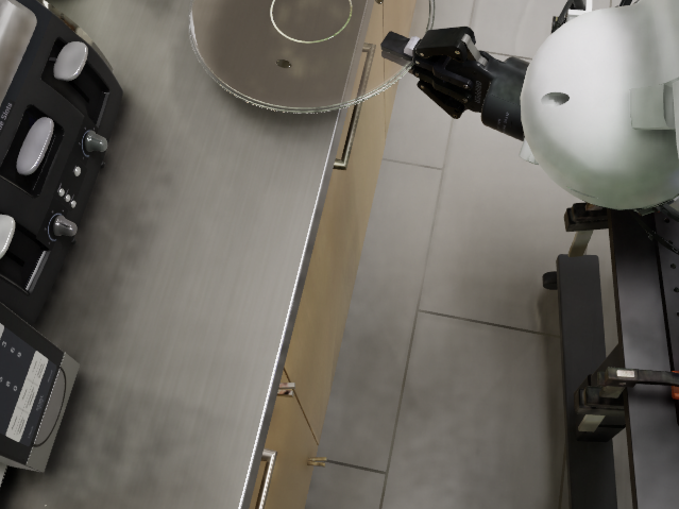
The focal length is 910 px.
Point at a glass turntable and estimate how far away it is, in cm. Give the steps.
Pixel: (252, 4)
Opposite edges: (188, 14), (434, 14)
Apparent span = 434 - 188 = 246 px
True span ≈ 26.3 cm
Depth = focal length * true span / apparent span = 910 * 26.3 / 246 = 97.3 cm
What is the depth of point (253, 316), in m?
0.842
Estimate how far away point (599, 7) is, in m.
2.048
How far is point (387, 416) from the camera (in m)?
1.646
